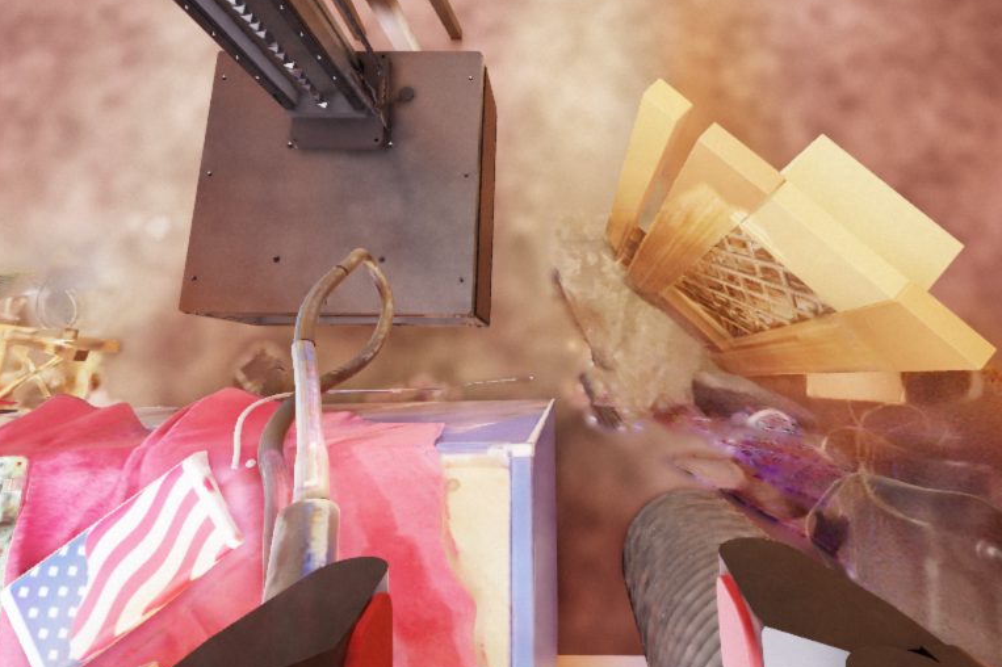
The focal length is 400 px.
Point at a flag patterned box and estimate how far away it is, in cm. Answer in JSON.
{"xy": [167, 516], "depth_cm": 26.9}
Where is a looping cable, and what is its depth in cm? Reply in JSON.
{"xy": [310, 426], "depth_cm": 26.0}
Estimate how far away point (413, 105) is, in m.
0.765
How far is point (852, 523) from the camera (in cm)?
91.2
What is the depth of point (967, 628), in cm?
85.6
